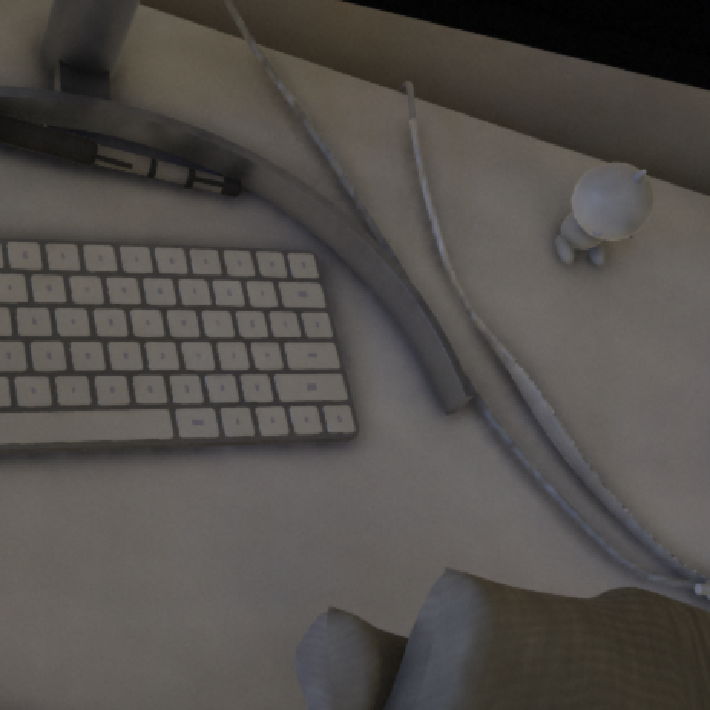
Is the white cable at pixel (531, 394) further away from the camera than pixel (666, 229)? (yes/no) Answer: no
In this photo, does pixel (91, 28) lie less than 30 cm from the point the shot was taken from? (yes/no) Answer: no
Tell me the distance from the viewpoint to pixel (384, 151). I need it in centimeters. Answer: 74.0
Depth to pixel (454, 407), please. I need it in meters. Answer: 0.647
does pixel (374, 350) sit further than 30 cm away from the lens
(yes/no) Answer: yes
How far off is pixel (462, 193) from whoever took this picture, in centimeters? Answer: 75.0
